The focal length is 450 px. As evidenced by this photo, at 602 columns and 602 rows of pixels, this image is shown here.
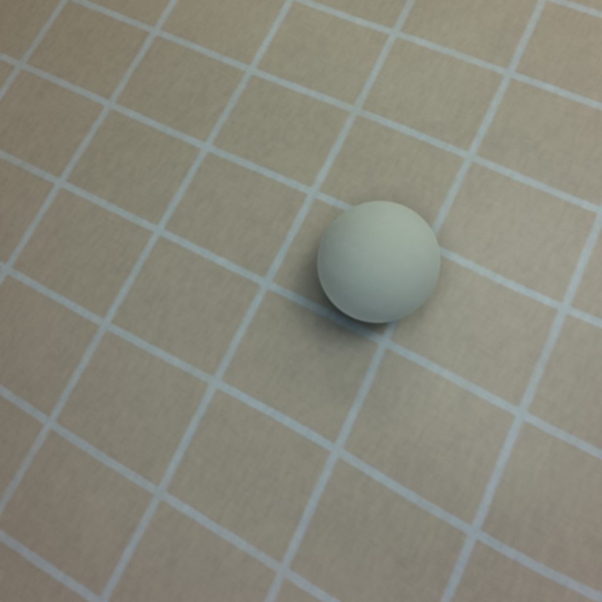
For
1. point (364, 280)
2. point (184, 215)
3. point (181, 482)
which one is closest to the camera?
point (364, 280)

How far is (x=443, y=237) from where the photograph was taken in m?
0.170

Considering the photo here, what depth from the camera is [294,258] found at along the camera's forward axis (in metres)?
0.172

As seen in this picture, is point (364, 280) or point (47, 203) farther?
point (47, 203)

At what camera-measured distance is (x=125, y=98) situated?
0.630 ft

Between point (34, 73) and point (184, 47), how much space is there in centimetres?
6.8

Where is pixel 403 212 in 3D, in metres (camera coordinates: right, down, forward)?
(0.031, -0.027, 0.136)

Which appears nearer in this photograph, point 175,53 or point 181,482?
point 181,482

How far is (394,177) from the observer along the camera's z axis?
0.176 m

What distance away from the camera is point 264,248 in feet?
0.571

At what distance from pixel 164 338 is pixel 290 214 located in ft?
0.223

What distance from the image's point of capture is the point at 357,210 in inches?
5.46

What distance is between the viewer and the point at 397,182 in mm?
175

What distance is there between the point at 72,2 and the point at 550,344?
25.0cm

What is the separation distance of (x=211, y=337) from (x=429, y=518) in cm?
9.9

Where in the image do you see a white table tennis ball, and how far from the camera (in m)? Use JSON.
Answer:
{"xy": [385, 247], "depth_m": 0.129}

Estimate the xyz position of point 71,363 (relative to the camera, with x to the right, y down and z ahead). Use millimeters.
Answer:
(-87, 24, 170)

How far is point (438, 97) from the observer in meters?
0.181
